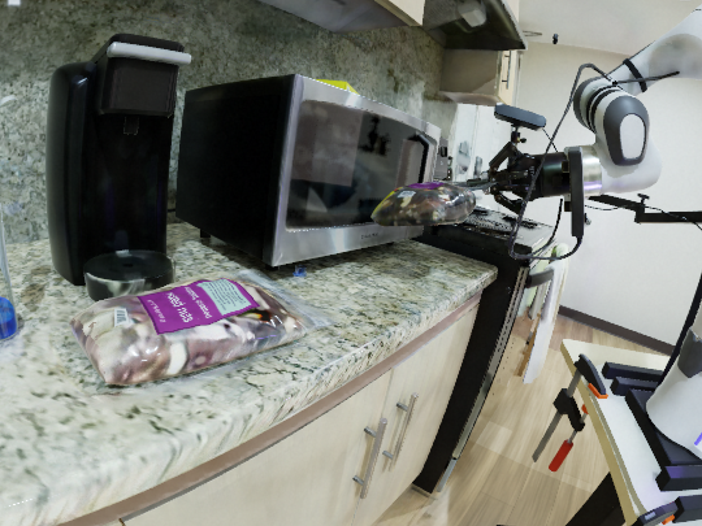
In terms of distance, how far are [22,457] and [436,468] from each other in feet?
3.725

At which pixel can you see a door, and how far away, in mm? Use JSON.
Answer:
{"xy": [285, 485], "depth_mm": 372}

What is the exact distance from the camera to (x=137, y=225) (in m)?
0.440

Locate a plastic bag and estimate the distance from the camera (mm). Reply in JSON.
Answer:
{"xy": [200, 339], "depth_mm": 273}

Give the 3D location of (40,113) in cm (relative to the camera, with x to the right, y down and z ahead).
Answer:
(-58.4, -28.0, 43.3)

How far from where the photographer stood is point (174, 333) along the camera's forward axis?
262mm

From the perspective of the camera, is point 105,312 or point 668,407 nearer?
point 105,312

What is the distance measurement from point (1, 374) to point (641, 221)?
1061 mm

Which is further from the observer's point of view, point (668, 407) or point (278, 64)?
point (278, 64)

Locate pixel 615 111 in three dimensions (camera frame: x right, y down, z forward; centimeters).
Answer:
(39.0, -22.1, 37.8)

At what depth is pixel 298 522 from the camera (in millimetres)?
435

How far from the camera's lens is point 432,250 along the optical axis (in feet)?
2.777

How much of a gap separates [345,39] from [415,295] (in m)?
0.897

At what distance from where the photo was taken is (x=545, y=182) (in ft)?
1.607

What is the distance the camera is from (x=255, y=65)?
77.8 centimetres

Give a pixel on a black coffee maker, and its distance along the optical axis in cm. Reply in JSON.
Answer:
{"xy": [90, 183], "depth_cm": 36.2}

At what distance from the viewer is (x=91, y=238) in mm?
383

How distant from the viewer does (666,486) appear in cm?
24.3

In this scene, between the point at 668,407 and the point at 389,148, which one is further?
the point at 389,148

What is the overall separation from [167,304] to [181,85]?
606mm
